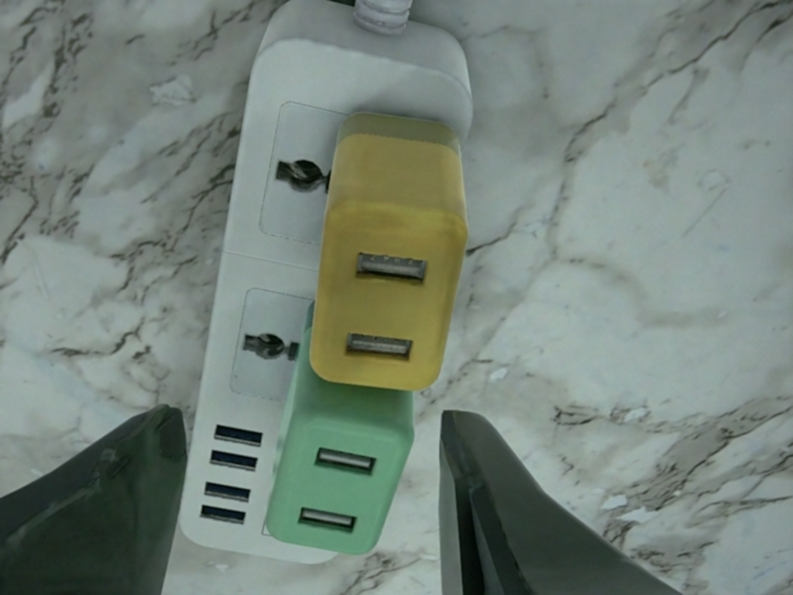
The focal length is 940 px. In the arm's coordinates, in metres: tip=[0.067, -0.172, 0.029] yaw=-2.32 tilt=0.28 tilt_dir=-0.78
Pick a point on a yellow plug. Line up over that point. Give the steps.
Yellow plug: at (417, 217)
Where the gripper would land: (333, 281)
Offset right in the picture ≈ 0.015 m
Offset up in the picture ≈ 0.013 m
Picture right, in the arm's axes = (cos(yaw), sin(yaw)) = (cos(-2.32), sin(-2.32)) = (-0.681, -0.732)
Picture up, in the arm's axes = (-sin(yaw), cos(yaw)) = (0.732, -0.681)
Move = offset right × picture right + offset up × picture up = 0.015 × (-0.681, -0.732) + 0.013 × (0.732, -0.681) = (-0.001, -0.020) m
New position = tip + move = (0.067, -0.172) + (-0.001, -0.020) = (0.066, -0.192) m
Length of the move = √((-0.001)² + (-0.020)²) = 0.02002 m
Lined up to begin with (within 0.02 m)? 0.02002 ≥ 0.02, so no
